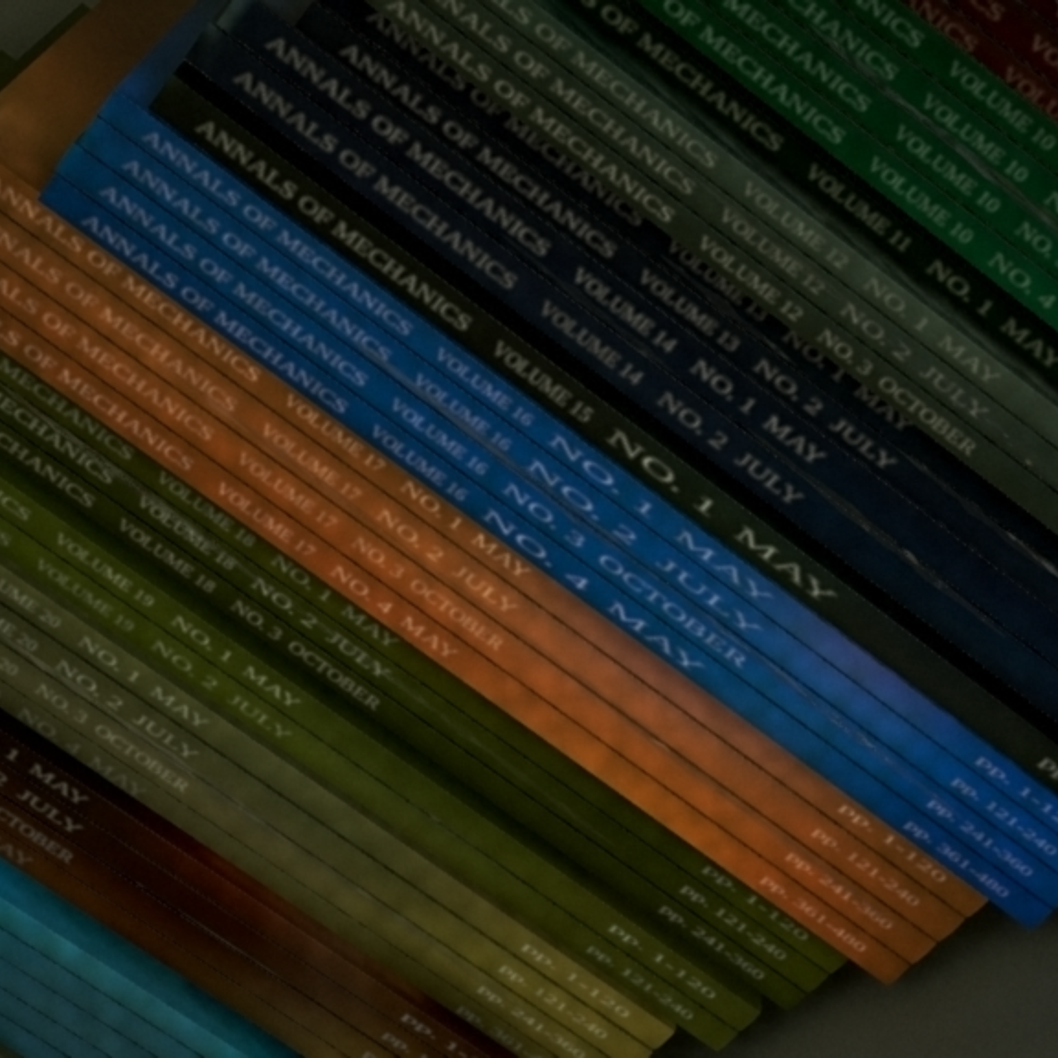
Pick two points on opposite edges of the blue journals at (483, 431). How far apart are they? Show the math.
True span ~ 20.6 cm
Edges: (117, 86), (955, 876)
Span in the image = sqrt((955 - 117)**2 + (876 - 86)**2) = 1152 px
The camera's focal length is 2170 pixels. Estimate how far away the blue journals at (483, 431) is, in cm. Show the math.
Distance = focal length * true span / span in the image = 2170 * 20.6 / 1152 = 38.8 cm
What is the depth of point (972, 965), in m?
0.415
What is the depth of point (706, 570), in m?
0.382
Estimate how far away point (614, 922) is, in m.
0.417
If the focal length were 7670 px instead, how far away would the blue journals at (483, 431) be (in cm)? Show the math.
Distance = focal length * true span / span in the image = 7670 * 20.6 / 1152 = 137.2 cm
